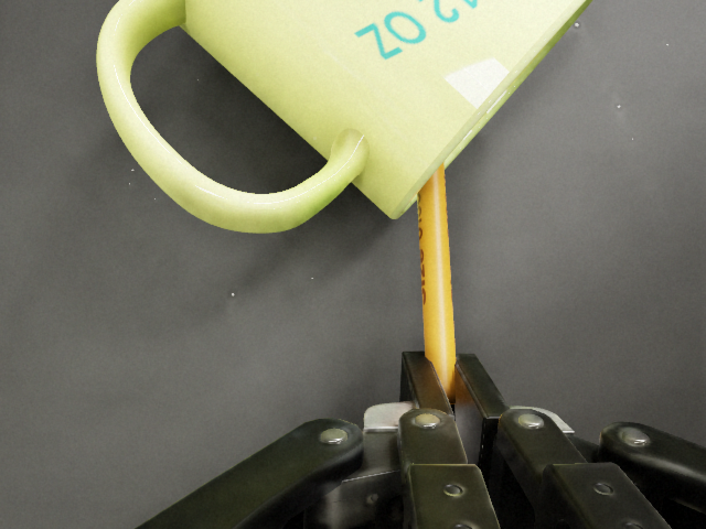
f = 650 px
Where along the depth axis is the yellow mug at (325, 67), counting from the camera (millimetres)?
The depth is 144 mm.

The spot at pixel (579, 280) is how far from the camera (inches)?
That's 8 in.

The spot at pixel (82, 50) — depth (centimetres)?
I'd estimate 21 cm.

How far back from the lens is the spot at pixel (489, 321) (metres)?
It's about 0.21 m away.

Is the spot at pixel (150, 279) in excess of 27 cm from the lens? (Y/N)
N

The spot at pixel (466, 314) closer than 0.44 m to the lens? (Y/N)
Y

